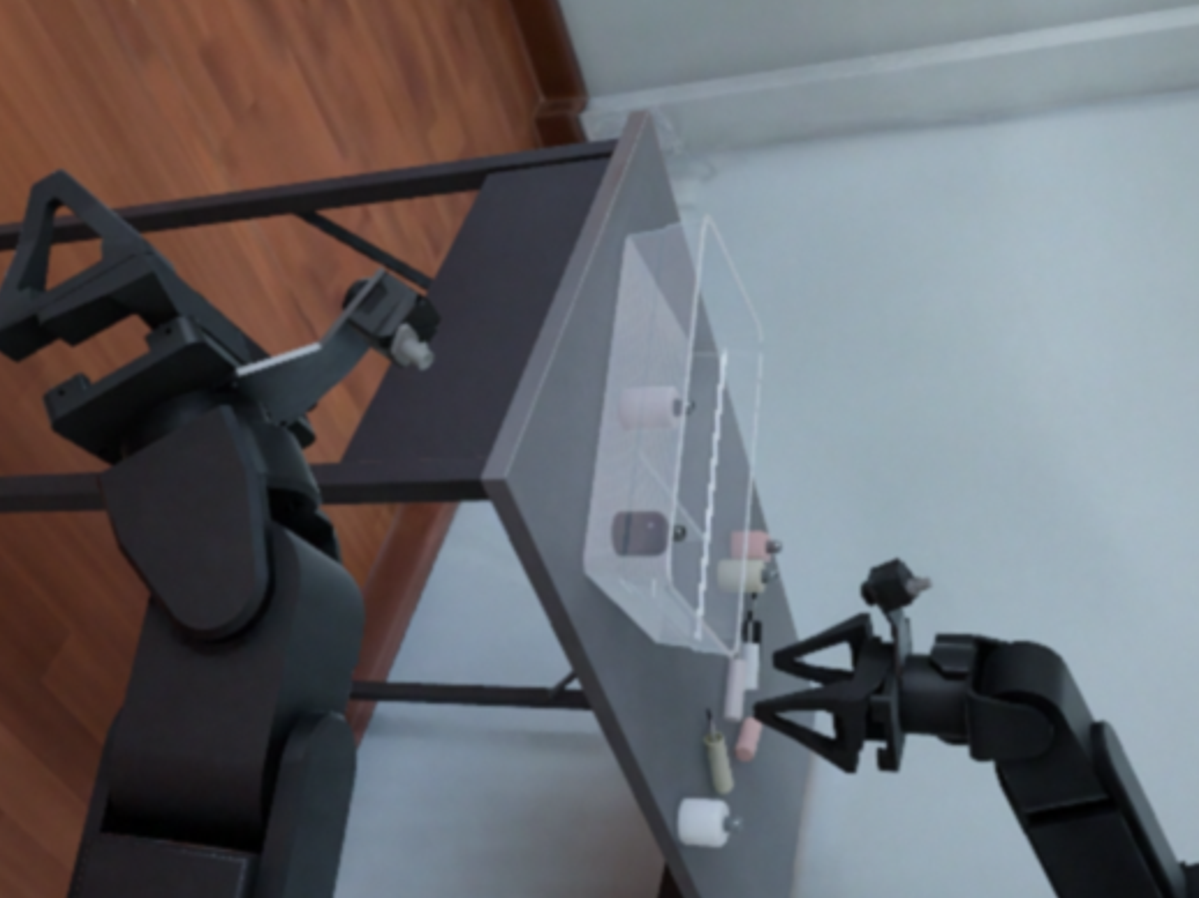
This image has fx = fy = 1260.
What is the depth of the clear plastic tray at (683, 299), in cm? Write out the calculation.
Actual size ≈ 30.3 cm
Edges: (658, 643), (691, 222)
Apparent size = √((691 - 658)² + (643 - 222)²) = 422 px
Depth = focal length × actual size / apparent size = 1260 × 30.3 / 422 = 90.5 cm
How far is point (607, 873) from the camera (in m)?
1.491
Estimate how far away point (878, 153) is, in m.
2.396
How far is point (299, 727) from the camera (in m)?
0.426
